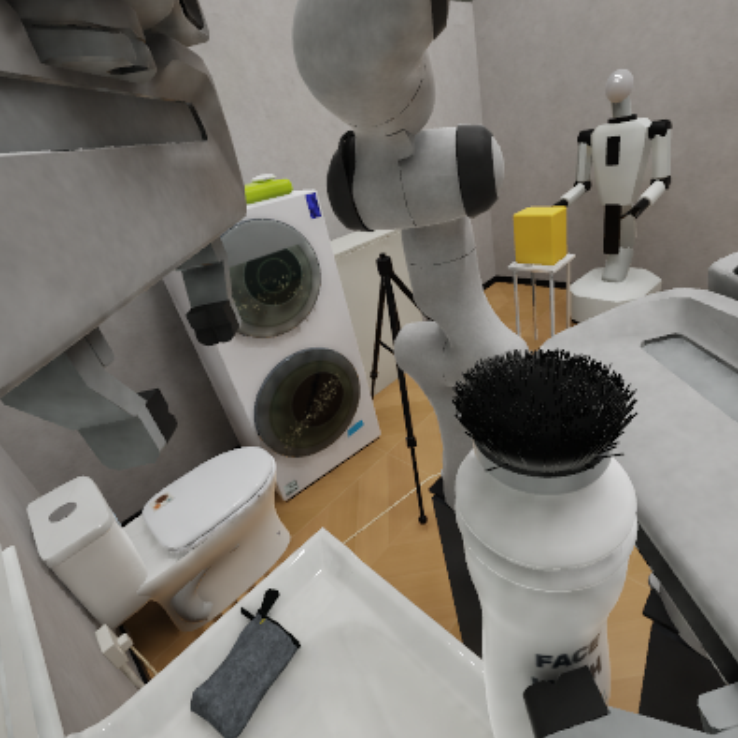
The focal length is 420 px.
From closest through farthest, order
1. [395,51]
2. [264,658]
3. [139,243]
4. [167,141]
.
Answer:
[139,243] → [167,141] → [395,51] → [264,658]

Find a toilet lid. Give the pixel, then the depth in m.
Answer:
(182, 524), 1.542 m

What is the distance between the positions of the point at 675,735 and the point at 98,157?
189mm

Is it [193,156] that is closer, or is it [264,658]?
[193,156]

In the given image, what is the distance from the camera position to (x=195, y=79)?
176 millimetres

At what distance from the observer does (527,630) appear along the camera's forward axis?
93mm

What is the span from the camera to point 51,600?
3.733 ft

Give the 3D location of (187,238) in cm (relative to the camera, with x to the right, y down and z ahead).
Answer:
(-6.5, -4.9, 15.6)

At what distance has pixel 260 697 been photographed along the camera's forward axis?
70.8 centimetres

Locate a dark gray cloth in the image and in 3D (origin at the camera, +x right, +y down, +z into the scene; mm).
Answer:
(228, 694), at (-206, 491, 702)

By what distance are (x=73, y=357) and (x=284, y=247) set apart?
1.65 meters

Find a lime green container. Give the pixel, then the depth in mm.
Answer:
[253,193], 1618 mm

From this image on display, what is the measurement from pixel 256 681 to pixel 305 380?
127.6 centimetres

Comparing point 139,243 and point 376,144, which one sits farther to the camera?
point 376,144

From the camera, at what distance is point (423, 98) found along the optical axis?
37.9 cm

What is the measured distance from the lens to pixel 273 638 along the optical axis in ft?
2.48

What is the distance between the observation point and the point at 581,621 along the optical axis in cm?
8.7

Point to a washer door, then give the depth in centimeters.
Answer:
(284, 419), 190.9 centimeters

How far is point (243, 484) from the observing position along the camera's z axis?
1.64 metres

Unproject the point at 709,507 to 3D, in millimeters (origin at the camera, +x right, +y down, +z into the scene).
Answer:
(87, 35, 100)

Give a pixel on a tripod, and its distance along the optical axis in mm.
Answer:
(391, 301), 1743 mm
